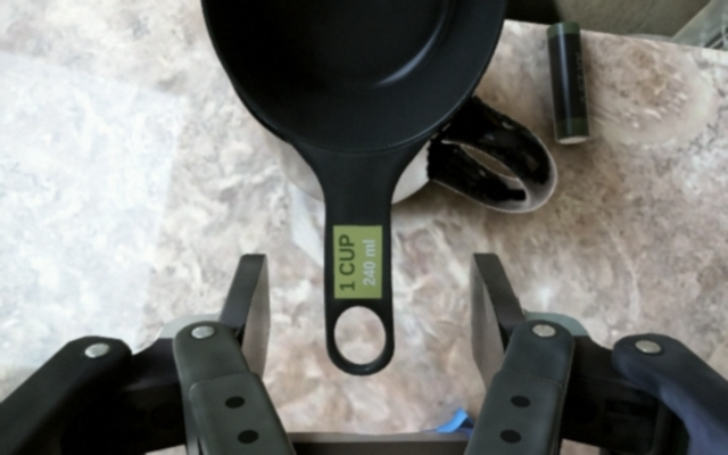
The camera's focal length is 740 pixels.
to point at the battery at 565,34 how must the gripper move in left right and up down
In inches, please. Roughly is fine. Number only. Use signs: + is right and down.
[3, -2]
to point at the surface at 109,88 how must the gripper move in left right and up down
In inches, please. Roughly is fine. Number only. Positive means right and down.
[-4, -1]
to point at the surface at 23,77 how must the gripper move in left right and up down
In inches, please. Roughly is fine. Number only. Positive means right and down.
[-6, -1]
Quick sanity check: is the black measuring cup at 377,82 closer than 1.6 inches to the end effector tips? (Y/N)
N
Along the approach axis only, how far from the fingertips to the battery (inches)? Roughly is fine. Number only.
6
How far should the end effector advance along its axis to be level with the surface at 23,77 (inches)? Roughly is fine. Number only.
6
